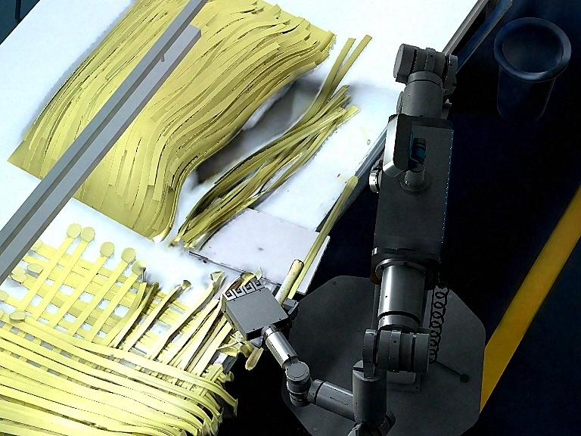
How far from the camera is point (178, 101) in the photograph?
437.8cm

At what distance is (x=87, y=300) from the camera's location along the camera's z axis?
424.0 centimetres

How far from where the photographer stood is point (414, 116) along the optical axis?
3.75 m

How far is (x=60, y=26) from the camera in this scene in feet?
15.54

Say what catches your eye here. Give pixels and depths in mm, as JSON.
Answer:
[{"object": "palm leaf strips", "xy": [225, 185], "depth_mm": 4399}, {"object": "round tapered container", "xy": [526, 81], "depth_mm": 5156}, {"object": "woven strips", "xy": [129, 358], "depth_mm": 4134}]

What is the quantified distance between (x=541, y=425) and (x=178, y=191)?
4.776 ft

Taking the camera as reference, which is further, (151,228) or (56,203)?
(151,228)

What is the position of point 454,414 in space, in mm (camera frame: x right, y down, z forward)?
(489, 587, 4447)

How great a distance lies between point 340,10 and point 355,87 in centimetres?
30.1

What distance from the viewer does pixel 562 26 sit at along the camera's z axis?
18.676 feet

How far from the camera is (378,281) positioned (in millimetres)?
3671

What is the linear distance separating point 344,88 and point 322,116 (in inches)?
4.56

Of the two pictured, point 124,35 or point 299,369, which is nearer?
point 299,369

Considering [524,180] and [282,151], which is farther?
[524,180]

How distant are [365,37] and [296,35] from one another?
0.23m

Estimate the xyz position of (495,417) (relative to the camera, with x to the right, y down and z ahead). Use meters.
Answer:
(0.674, 0.654, 4.884)

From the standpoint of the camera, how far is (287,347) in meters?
3.78

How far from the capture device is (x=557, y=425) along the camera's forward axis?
4.87 m
